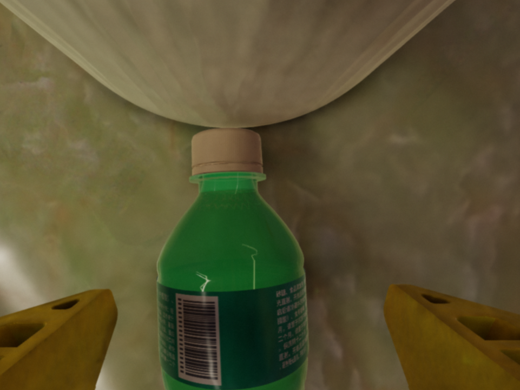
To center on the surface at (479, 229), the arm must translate right.
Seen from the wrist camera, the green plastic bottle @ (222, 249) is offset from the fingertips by one centimetre to the left.
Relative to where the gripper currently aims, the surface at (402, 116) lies nine centimetres to the right and four centimetres up.
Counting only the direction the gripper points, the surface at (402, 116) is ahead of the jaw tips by ten centimetres.
